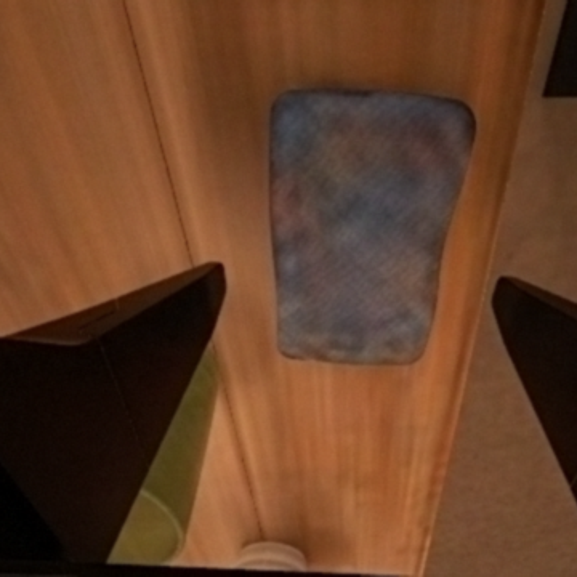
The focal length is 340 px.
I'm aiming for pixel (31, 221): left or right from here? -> Left.
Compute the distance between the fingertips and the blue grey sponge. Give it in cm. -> 2.8 cm.
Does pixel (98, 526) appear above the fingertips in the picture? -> No.
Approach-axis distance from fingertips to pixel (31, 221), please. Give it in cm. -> 4.9 cm.
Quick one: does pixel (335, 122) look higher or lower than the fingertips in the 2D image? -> Higher.
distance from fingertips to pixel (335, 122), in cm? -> 5.1 cm.
